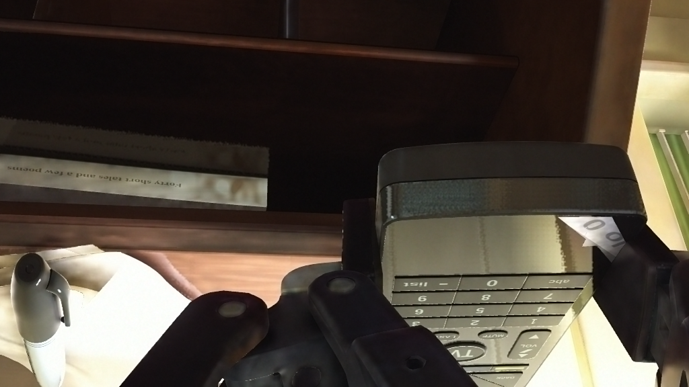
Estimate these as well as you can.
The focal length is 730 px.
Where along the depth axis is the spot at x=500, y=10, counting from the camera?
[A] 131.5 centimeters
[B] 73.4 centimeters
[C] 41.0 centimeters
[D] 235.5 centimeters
C
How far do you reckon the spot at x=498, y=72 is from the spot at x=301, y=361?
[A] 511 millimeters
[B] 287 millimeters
B
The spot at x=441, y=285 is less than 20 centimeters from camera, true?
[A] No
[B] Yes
B
